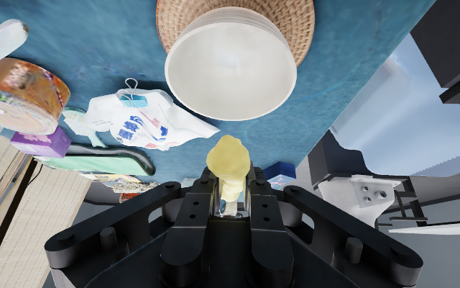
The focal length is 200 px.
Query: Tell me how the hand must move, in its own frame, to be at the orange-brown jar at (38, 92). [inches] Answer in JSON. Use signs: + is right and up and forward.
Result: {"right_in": -10, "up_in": 2, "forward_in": 4}
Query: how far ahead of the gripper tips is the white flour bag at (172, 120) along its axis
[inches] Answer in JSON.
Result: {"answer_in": 6}
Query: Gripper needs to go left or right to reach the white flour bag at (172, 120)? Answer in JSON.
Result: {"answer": "left"}
